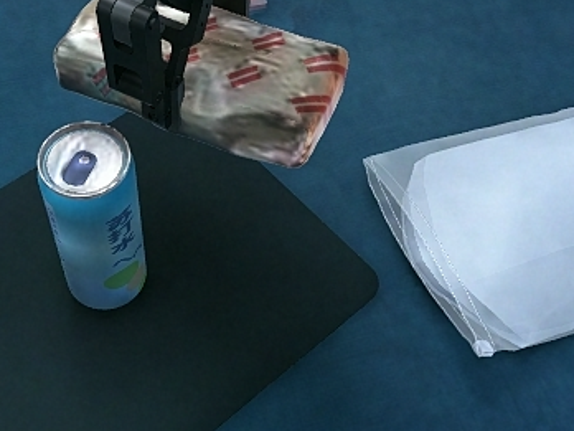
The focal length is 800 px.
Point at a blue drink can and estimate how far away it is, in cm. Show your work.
Position in the image: (83, 217)
Endpoints: (49, 221), (139, 209)
Size in pixels = sqrt((139 - 49)^2 + (221 - 209)^2) = 91 px
Real size: about 5.4 cm
Distance from the camera = focal length * real size / size in pixels = 800 * 5.4 / 91 = 47.5 cm
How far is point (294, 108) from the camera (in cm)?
39.9
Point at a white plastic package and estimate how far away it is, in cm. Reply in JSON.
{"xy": [492, 200], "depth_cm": 55.0}
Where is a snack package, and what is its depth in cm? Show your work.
Position in the image: (272, 101)
Endpoints: (236, 154), (278, 28)
Size in pixels = sqrt((278 - 236)^2 + (154 - 28)^2) = 133 px
Real size: about 7.1 cm
Distance from the camera = focal length * real size / size in pixels = 800 * 7.1 / 133 = 42.7 cm
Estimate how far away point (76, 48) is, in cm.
42.9
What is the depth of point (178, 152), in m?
0.636
